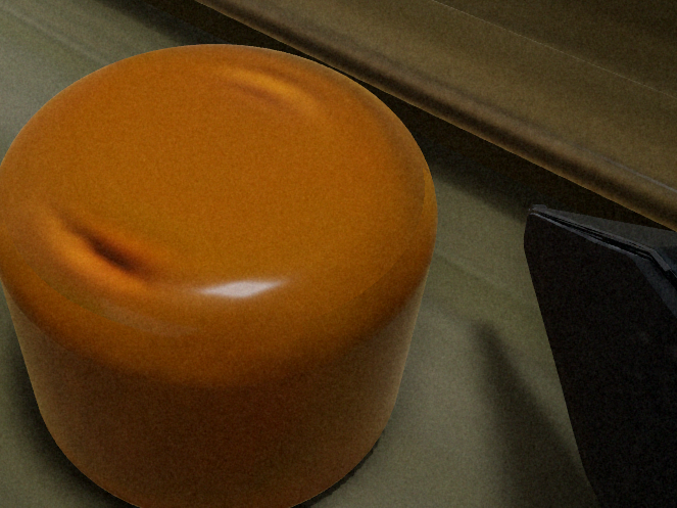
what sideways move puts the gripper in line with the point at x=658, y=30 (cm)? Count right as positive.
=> 8
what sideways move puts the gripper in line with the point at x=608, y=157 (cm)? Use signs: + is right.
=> 6
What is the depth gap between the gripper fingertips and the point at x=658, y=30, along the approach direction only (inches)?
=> 2
